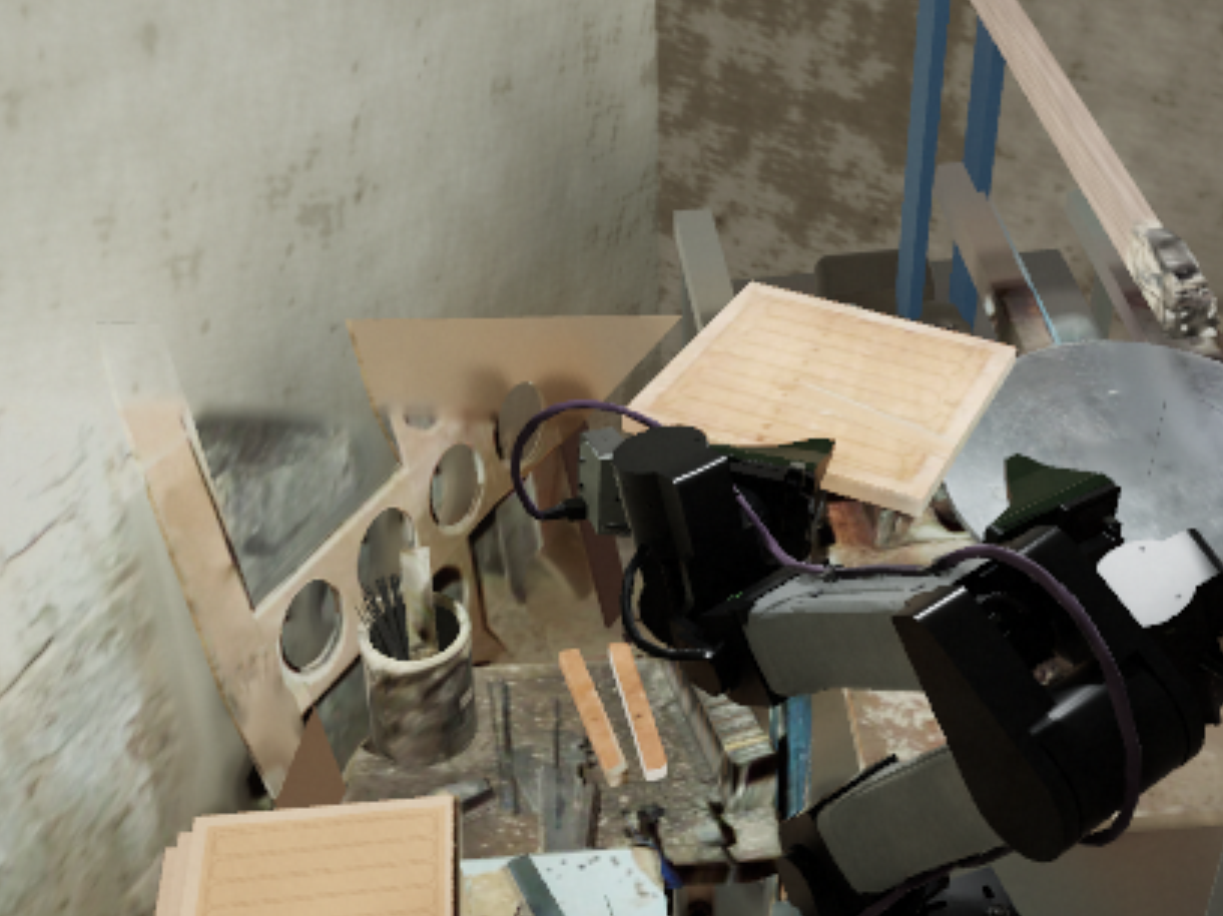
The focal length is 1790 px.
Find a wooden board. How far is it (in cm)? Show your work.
Position in the image: (797, 373)
Opposite edges: (682, 349), (970, 433)
Apparent span = √((970 − 682)² + (433 − 349)²) = 300 px
Real span ≈ 22.2 cm
Distance from the camera = focal length × real span / apparent span = 1790 × 22.2 / 300 = 132.5 cm
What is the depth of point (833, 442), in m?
1.202
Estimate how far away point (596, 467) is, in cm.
113.4
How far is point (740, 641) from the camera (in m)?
0.970
